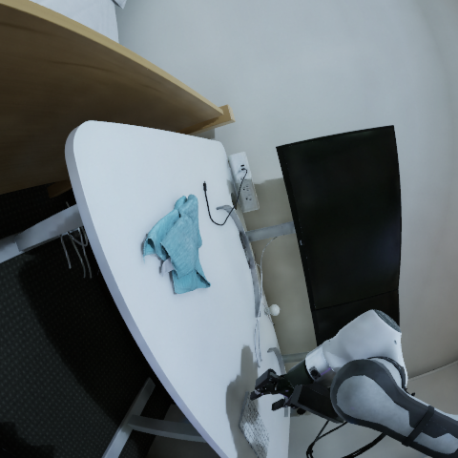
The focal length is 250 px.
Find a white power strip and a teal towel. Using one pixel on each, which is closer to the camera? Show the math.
White power strip: pixel (250, 195), depth ≈ 90.5 cm
Teal towel: pixel (169, 241), depth ≈ 35.4 cm
Depths: 35.4 < 90.5
Closer: teal towel
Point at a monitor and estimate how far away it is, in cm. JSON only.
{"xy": [338, 230], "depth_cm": 74.6}
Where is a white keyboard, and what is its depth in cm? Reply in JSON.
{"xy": [248, 421], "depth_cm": 49.7}
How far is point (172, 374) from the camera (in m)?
0.303
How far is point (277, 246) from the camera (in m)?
1.014
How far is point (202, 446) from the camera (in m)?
1.090
